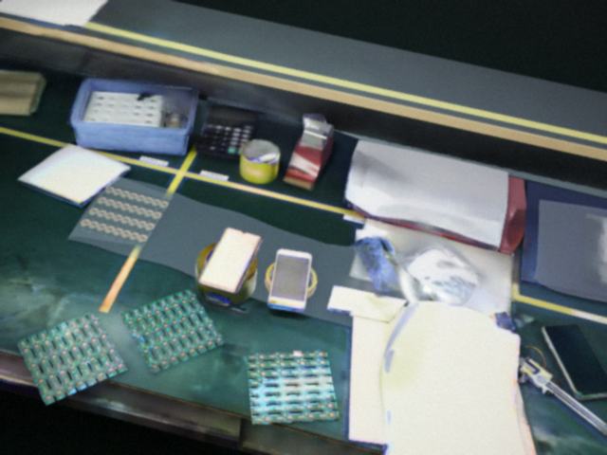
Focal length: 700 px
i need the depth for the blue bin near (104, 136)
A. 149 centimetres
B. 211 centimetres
A

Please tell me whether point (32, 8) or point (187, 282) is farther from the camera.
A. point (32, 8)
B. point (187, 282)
A

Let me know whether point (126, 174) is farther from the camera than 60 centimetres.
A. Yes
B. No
A

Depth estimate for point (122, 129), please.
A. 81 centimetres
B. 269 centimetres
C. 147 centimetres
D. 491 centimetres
C

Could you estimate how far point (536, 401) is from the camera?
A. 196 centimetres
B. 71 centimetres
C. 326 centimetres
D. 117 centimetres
D

